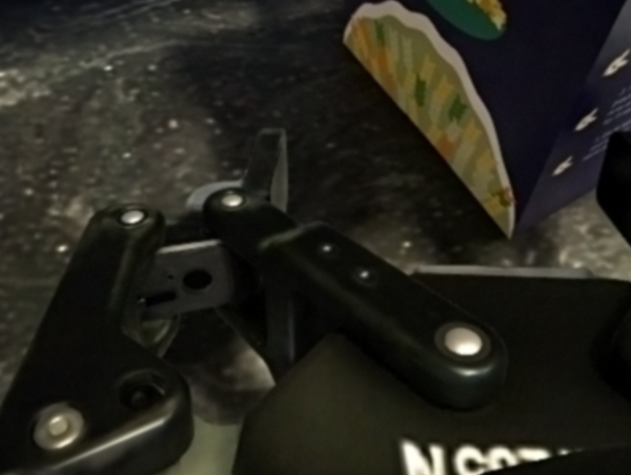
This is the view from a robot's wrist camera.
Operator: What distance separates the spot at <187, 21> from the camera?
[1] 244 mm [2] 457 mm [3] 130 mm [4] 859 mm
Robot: 1
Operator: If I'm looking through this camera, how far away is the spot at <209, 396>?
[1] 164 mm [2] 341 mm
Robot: 1
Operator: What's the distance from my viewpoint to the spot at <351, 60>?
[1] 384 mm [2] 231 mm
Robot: 2
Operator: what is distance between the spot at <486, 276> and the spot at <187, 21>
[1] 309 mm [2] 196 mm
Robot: 2
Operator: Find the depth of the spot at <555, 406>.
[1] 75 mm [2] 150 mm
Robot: 1
